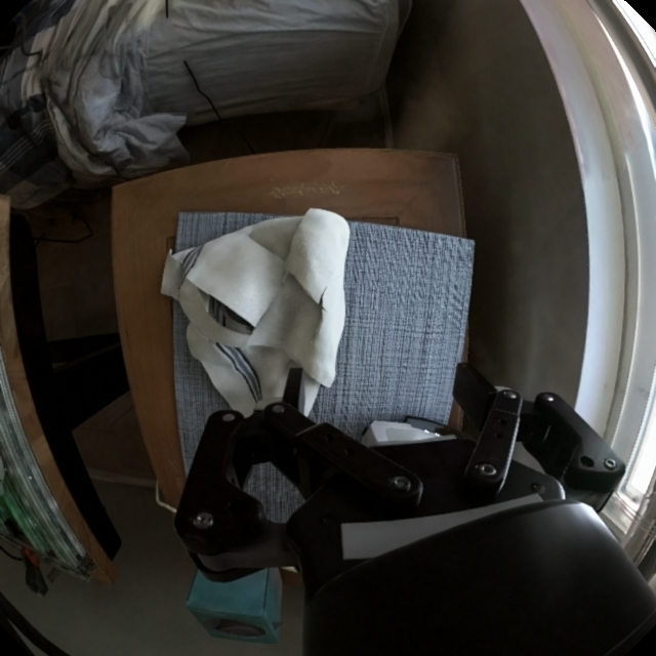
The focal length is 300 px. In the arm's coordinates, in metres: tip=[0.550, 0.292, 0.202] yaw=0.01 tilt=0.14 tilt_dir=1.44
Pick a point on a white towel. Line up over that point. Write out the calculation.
White towel: at (292, 301)
Where the gripper would land: (350, 327)
Gap right in the picture ≈ -0.056 m
Gap up in the picture ≈ 0.032 m
Picture right, in the arm's axes = (cos(yaw), sin(yaw)) = (cos(0.01), sin(0.01)) = (1.000, 0.010)
Picture up, in the arm's axes = (-sin(yaw), cos(yaw)) = (-0.010, 1.000)
Move = gap right * picture right + gap up * picture up = -0.056 * (1.000, 0.010) + 0.032 * (-0.010, 1.000) = (-0.056, 0.031) m
New position = tip + move = (0.550, 0.292) + (-0.056, 0.031) = (0.494, 0.323) m
Length of the move = sqrt((-0.056)^2 + 0.031^2) = 0.064 m
Lined up before moving (within 0.02 m)? 0.064 >= 0.02, so no
